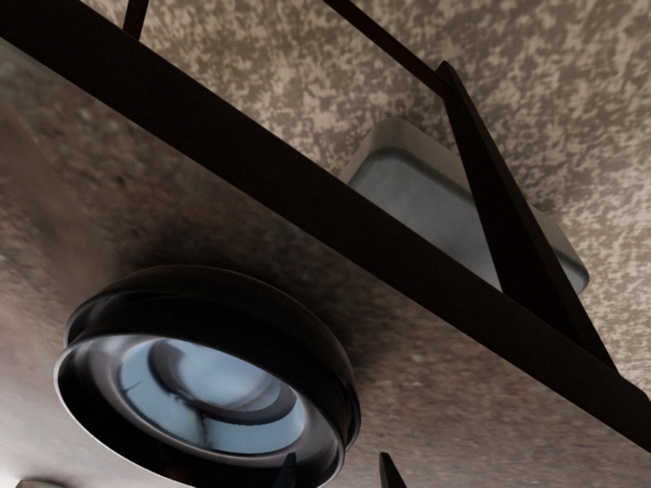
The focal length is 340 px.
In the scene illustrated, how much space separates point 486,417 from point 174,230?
0.139 m

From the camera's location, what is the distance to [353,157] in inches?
33.24

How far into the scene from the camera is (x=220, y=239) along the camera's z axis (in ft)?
0.358

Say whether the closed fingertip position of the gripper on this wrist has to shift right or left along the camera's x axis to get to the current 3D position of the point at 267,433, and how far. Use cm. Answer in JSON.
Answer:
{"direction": "left", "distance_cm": 2.7}

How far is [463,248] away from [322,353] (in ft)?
2.390

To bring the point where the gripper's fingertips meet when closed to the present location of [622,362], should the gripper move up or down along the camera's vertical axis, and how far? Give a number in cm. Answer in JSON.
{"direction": "down", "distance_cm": 36.4}

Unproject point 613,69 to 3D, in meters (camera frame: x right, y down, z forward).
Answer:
(0.609, -0.369, 0.728)

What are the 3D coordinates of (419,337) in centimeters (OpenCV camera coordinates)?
(3.3, 3.3, 11.9)

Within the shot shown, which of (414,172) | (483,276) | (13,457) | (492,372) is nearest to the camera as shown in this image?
(492,372)

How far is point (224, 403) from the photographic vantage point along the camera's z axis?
14.1cm

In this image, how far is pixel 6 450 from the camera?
0.913 feet

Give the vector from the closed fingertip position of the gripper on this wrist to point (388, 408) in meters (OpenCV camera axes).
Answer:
(0.023, 0.006, 0.042)

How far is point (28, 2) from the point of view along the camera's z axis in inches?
3.83

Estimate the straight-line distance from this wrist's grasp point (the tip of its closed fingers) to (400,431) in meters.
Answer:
0.062

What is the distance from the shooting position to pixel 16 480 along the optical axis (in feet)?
1.137

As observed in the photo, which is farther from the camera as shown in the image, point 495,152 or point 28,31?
point 495,152

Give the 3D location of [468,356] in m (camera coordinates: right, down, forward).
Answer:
(0.050, 0.039, 0.121)

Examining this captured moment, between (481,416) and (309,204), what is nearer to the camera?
(309,204)

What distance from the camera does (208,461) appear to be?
0.484ft

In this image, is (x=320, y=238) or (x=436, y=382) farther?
(x=436, y=382)

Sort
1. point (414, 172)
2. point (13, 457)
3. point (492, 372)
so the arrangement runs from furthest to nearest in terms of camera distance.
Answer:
point (414, 172) → point (13, 457) → point (492, 372)

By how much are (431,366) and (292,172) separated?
0.284ft

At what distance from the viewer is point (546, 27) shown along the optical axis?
70.6 centimetres

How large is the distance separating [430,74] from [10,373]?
0.621 metres

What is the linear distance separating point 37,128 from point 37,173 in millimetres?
16

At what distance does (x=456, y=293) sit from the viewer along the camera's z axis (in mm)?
128

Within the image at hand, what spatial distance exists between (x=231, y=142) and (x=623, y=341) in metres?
1.548
